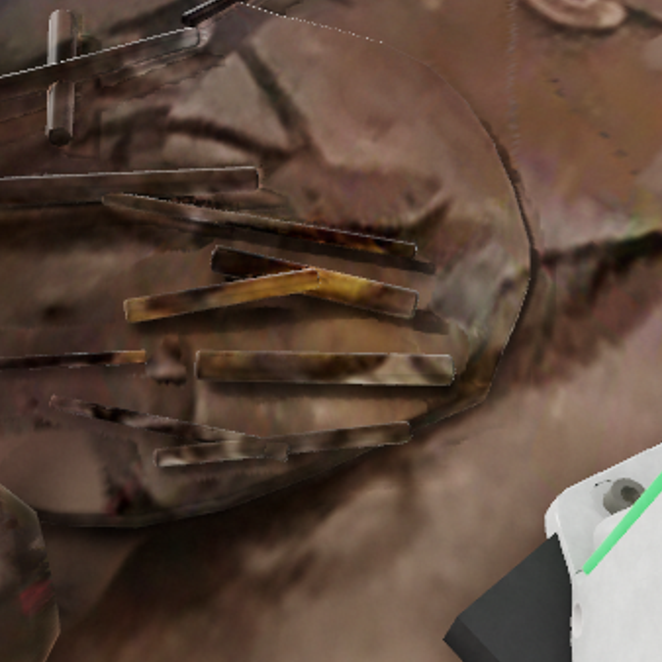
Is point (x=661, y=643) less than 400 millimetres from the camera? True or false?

True.

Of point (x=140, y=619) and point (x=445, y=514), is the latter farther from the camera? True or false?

True.

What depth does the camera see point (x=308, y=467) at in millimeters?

298

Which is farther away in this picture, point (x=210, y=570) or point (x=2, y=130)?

point (x=2, y=130)

